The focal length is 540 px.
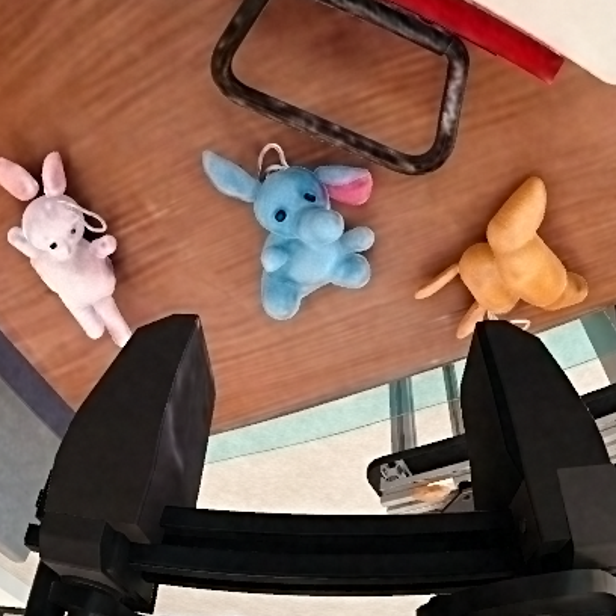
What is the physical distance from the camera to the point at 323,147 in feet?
0.806

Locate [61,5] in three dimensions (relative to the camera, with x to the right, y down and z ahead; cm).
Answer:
(-12.1, -14.1, 21.1)

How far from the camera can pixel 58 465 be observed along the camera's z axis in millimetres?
75

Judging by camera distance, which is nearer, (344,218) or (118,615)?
(118,615)

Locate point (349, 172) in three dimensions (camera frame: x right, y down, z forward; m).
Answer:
(0.018, -0.061, 0.238)

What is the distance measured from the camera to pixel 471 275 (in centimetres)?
25.5

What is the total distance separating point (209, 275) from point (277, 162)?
0.256ft

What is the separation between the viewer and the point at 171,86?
0.234 m

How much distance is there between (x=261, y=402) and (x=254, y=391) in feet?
0.034

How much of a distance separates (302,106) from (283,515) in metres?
0.200

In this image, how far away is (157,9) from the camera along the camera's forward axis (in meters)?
0.212

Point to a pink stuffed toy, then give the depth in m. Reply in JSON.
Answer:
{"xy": [76, 264], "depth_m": 0.267}

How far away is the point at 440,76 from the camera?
0.220 m

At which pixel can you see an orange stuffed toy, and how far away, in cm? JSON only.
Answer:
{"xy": [512, 272], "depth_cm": 24.4}

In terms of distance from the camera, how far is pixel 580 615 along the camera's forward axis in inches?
2.36

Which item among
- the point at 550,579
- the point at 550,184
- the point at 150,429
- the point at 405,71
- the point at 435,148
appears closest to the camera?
the point at 550,579

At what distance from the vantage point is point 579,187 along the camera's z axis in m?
0.243

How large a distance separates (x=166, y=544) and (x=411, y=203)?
0.215 m

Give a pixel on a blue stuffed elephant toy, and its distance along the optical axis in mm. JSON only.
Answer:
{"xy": [311, 236], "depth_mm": 223}

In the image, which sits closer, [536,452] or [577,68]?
[536,452]
